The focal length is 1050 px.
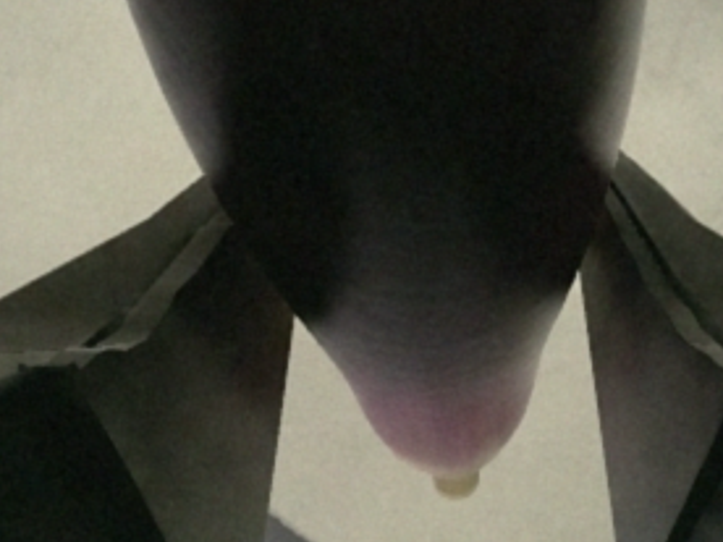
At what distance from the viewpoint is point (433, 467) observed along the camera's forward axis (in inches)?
6.90

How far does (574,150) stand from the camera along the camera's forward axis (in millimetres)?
89

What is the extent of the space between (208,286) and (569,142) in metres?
0.04

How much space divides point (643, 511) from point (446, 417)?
0.05 meters

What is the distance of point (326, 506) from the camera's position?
54.0 cm

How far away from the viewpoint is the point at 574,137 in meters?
0.09

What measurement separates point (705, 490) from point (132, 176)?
39.7cm

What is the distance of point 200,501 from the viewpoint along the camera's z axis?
0.334ft

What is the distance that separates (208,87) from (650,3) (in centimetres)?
29.1

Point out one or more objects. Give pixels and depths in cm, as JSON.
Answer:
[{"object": "dark purple fake food", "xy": [425, 72], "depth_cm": 7.1}]

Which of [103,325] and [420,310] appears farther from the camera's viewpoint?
[420,310]

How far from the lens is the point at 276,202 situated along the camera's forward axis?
0.300 ft

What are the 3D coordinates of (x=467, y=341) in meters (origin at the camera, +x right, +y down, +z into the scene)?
(0.012, 0.008, 0.117)

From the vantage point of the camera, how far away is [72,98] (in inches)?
17.33

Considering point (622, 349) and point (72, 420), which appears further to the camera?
point (622, 349)

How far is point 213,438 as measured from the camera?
10.5cm

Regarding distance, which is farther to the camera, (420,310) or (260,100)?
(420,310)

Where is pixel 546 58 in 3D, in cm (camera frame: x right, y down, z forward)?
(1.3, -1.5, 7.5)
